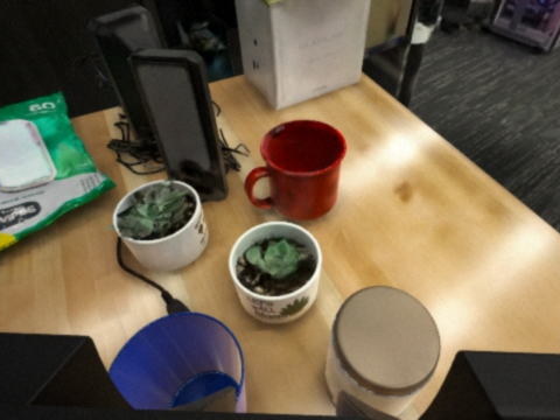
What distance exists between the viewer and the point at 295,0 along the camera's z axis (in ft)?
1.479

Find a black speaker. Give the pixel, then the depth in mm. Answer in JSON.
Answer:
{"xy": [184, 117], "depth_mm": 359}

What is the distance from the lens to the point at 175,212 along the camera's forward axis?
36.5 cm

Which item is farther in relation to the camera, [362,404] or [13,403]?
[362,404]

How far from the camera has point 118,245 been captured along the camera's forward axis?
1.271 feet

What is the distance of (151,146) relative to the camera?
490 millimetres

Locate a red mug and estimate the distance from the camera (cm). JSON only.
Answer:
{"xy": [294, 177], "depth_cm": 35.7}

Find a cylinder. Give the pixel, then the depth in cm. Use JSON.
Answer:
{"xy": [397, 352], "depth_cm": 21.8}

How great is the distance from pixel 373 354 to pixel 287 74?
0.415m

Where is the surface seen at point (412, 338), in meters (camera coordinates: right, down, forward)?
(0.084, 0.081, 0.223)

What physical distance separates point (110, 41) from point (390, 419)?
411 millimetres

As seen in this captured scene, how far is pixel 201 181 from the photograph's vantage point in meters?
0.419

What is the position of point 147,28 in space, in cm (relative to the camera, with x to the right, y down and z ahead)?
(-13.6, -18.8, 38.6)

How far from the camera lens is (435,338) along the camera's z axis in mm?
221

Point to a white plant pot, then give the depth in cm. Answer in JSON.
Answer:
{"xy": [275, 292], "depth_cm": 31.5}

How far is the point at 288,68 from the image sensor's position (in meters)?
0.513

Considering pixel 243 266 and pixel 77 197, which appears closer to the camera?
pixel 243 266

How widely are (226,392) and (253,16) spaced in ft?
1.591

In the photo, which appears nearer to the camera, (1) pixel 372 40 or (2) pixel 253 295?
(2) pixel 253 295

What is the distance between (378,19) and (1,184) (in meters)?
1.124

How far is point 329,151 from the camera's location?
40.9 cm
